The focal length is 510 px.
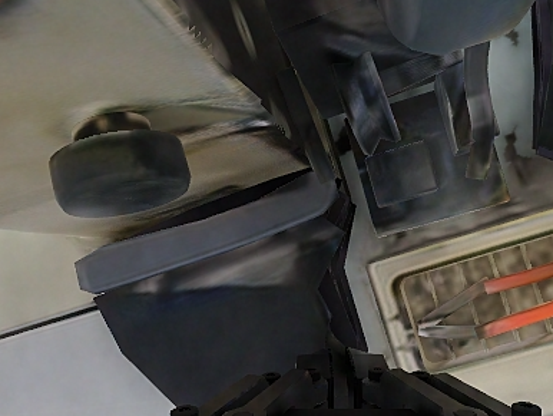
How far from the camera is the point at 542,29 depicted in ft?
0.747

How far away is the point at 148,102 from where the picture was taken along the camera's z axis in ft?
0.449

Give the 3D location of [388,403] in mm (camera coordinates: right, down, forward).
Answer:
(33, 57, 144)

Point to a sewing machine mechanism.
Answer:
(450, 145)

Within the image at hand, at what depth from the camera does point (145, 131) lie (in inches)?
5.19

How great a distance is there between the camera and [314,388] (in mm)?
154

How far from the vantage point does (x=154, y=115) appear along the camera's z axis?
0.146m

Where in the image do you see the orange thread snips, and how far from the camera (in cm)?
(489,286), 23.3 cm

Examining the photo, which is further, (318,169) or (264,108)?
(318,169)

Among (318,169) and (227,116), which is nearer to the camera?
(227,116)

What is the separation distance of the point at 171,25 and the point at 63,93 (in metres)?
0.034

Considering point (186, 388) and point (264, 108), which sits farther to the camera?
point (186, 388)

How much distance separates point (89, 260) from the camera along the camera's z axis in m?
0.237

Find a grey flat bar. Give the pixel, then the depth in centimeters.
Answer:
(115, 257), 23.4 centimeters

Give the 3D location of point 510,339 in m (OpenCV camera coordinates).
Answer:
(0.118, 0.066, 0.246)

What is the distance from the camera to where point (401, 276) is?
0.814 ft

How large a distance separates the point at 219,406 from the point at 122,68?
0.082 metres

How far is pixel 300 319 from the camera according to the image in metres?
0.234

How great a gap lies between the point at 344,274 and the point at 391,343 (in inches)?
1.62

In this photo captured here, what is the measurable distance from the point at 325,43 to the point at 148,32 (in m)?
0.087
